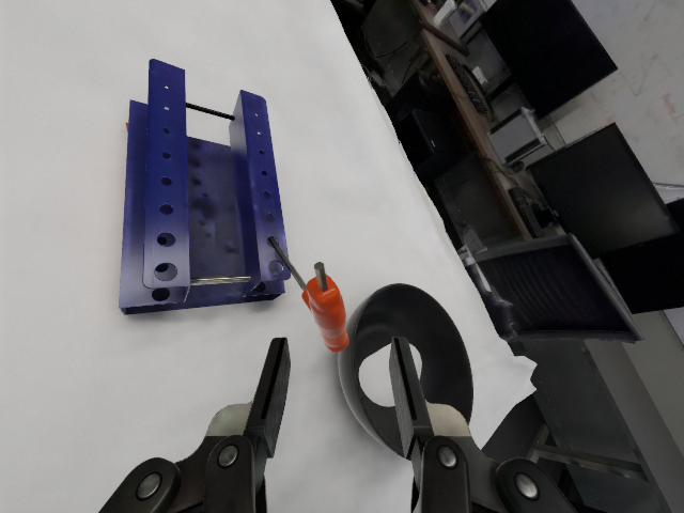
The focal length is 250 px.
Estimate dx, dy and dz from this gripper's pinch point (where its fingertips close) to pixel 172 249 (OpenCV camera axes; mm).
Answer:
(-108, -46, 46)

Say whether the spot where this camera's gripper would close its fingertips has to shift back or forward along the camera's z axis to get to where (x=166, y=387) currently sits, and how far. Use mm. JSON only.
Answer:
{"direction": "forward", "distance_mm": 82}

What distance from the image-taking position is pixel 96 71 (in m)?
0.251

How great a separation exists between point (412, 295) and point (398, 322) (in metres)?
0.046

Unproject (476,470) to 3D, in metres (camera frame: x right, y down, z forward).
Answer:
(0.038, 0.060, 0.071)

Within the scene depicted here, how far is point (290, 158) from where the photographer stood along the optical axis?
0.348 metres

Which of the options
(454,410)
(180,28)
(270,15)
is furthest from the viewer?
(270,15)

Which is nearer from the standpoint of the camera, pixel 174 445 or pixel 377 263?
pixel 174 445

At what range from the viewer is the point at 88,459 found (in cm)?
16.5

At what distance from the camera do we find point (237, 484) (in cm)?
6.5

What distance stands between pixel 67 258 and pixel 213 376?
144 millimetres

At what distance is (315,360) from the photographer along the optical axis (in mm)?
270

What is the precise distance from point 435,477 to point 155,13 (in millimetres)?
501

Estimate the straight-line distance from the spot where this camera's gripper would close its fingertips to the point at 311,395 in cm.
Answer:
17.2

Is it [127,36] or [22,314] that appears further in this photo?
[127,36]

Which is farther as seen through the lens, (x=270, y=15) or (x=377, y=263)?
(x=270, y=15)

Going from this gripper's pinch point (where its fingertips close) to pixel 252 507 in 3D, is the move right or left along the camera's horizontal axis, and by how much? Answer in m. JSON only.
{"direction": "left", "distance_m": 0.021}

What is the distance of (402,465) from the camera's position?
0.278 meters

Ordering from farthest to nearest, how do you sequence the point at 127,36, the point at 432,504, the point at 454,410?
the point at 127,36
the point at 454,410
the point at 432,504

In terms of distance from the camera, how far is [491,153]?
146.4cm

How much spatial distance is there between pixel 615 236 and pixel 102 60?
1893 millimetres

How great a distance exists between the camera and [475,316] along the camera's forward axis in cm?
39.7

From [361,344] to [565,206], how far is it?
63.54 inches

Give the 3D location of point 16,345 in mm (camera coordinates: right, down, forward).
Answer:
(-212, 58, 165)

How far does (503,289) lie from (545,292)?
0.146m

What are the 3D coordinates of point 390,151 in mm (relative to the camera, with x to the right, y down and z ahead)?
(90, -194, 466)

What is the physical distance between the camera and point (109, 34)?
0.888ft
